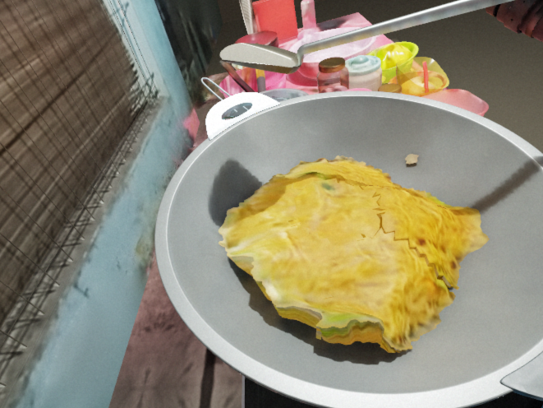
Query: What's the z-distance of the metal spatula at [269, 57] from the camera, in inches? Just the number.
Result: 13.3
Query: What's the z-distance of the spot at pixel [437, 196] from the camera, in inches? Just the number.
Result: 14.4
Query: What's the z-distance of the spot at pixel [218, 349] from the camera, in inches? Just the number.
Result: 8.5
